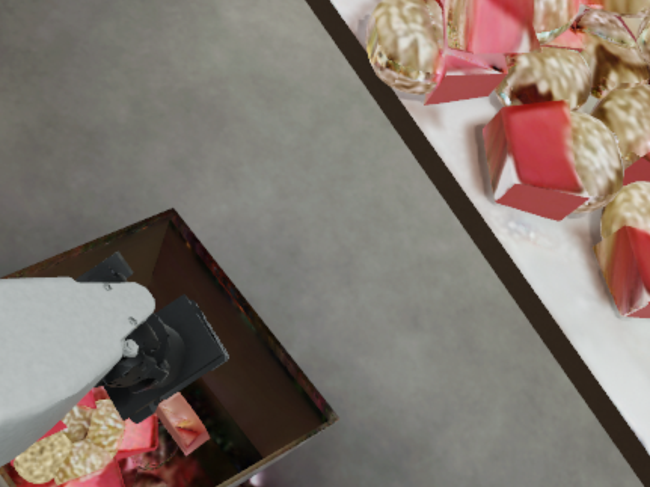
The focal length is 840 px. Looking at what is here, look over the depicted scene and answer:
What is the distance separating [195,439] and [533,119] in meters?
0.639

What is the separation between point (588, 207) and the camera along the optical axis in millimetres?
554

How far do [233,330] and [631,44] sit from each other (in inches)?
20.50

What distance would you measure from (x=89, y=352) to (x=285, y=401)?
425 millimetres

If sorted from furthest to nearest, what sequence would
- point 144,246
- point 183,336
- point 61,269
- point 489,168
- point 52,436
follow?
1. point 52,436
2. point 144,246
3. point 61,269
4. point 183,336
5. point 489,168

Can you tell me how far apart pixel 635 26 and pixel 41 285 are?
1.487 feet

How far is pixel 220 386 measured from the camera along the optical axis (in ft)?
3.519

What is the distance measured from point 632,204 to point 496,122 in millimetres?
104

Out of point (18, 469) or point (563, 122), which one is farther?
point (18, 469)

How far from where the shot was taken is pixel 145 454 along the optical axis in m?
1.040

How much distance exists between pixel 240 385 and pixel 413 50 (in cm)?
57.7

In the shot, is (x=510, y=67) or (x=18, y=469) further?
(x=18, y=469)

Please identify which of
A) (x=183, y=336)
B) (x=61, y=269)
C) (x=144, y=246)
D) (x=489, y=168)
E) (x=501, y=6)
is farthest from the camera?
(x=144, y=246)

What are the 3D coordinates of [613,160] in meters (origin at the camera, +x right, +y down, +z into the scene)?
(0.191, -0.055, 0.558)

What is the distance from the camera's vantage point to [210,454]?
3.539ft

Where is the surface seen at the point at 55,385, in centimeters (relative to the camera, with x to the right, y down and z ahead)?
(-16.0, 8.4, 49.3)

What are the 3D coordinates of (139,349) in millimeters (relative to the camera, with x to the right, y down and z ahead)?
(-130, 74, 586)

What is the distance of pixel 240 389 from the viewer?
3.349ft

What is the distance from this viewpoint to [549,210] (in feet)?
1.822

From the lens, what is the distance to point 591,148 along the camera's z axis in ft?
1.820

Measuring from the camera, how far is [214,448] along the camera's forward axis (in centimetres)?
108.3

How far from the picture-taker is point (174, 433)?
1.029m

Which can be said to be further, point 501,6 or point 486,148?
point 486,148
